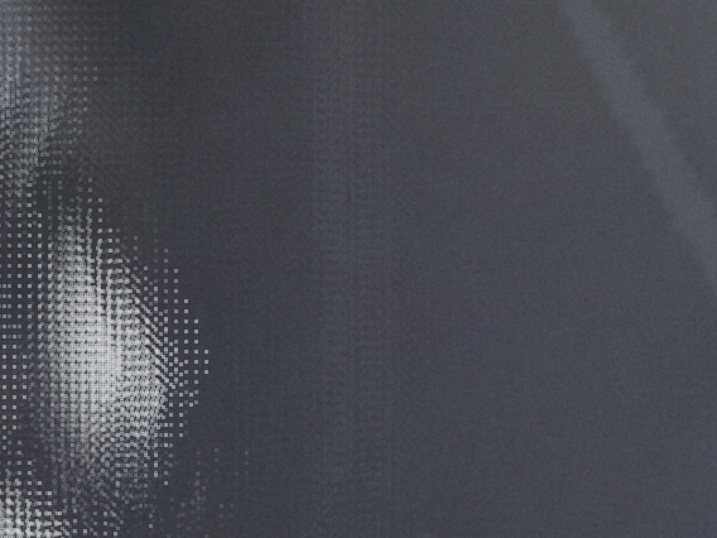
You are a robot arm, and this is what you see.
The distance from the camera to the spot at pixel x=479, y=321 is 11.3 centimeters.
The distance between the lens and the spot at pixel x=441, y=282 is 11.4 centimeters.
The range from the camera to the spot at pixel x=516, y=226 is 11.6 centimeters.
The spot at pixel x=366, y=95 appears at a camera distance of 12.0 centimeters.
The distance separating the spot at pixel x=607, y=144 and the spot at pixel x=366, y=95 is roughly 1.7 centimeters.
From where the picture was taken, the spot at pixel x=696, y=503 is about 10.8 centimeters away.
